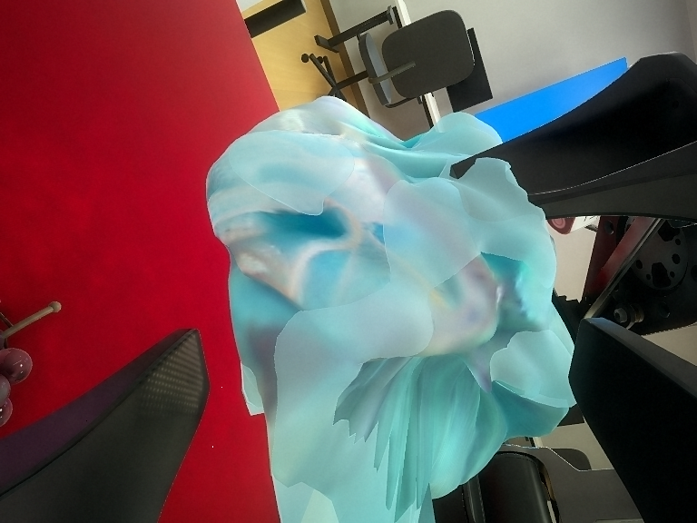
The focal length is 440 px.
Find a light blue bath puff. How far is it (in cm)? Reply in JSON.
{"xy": [363, 260], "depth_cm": 11.6}
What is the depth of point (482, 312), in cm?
11.0
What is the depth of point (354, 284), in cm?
11.3
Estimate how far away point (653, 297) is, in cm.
17.9
